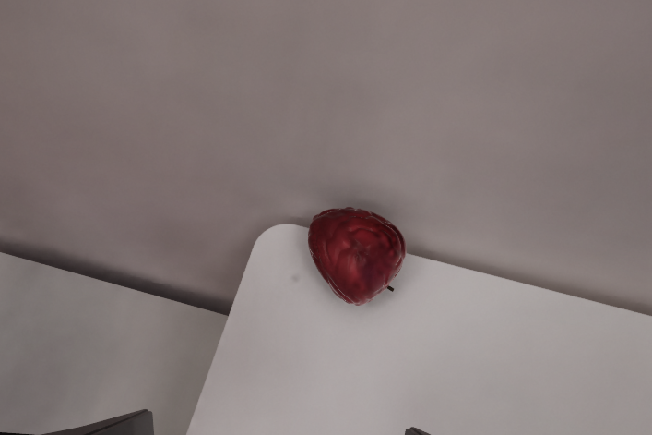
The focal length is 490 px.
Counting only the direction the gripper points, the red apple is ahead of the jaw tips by 7.3 inches.
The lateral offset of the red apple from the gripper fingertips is 1.3 inches to the right.
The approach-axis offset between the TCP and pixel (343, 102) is 7.6 inches.
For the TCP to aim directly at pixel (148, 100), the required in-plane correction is 4.4 inches to the left and 1.5 inches up.
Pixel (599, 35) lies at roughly 8.9 inches from the camera.
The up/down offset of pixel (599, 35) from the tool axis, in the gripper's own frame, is 3.9 inches up.
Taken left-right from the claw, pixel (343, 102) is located 1.1 inches to the right.
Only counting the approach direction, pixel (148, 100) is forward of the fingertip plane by 9.5 inches.
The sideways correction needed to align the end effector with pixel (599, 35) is 5.5 inches to the right.
